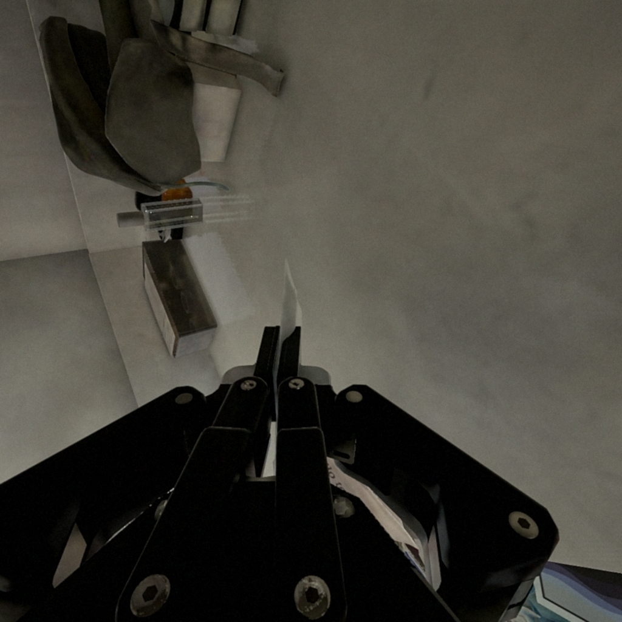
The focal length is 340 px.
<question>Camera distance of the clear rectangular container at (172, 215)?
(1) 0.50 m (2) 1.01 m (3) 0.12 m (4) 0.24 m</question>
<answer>1</answer>
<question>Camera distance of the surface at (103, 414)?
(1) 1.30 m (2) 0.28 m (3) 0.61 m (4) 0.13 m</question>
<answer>3</answer>
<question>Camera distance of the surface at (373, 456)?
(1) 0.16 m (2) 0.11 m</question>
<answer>2</answer>
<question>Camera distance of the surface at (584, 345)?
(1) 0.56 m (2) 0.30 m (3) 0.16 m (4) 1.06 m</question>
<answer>3</answer>
